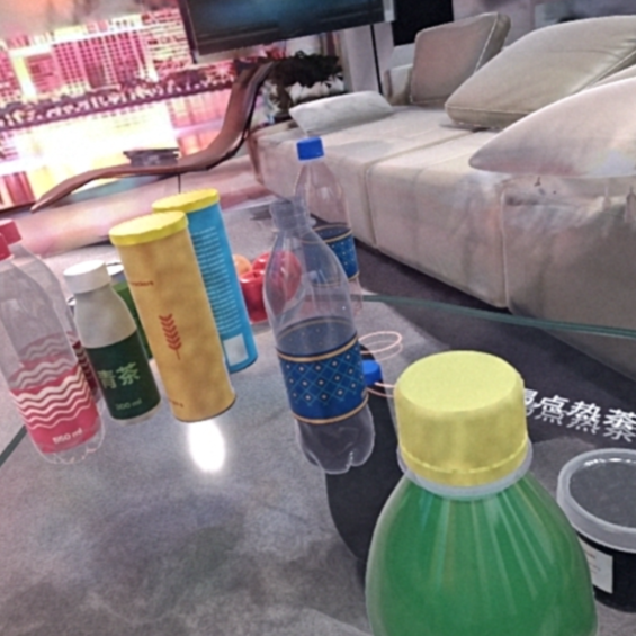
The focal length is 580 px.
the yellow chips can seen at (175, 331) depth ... 540 mm
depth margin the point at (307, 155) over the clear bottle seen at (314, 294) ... 259 mm
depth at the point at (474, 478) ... 129 mm
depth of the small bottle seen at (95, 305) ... 551 mm
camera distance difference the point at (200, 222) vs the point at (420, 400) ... 465 mm
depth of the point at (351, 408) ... 439 mm
